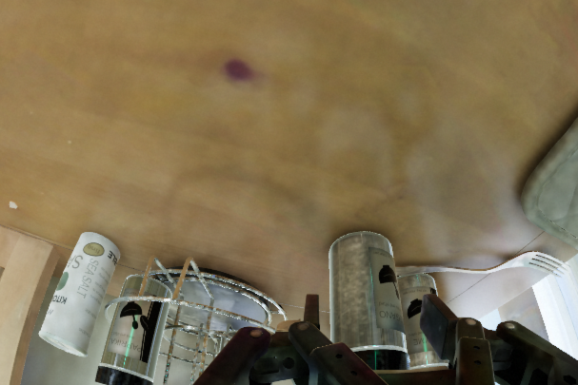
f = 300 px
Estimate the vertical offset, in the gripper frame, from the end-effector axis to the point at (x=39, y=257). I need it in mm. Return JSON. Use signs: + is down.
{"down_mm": -16}
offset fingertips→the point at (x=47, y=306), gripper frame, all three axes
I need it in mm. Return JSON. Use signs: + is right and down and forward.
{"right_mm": -363, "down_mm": 64, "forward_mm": 83}
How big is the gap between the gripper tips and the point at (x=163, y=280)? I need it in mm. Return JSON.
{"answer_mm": 161}
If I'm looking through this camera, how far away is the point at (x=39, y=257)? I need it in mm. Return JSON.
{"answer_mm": 193}
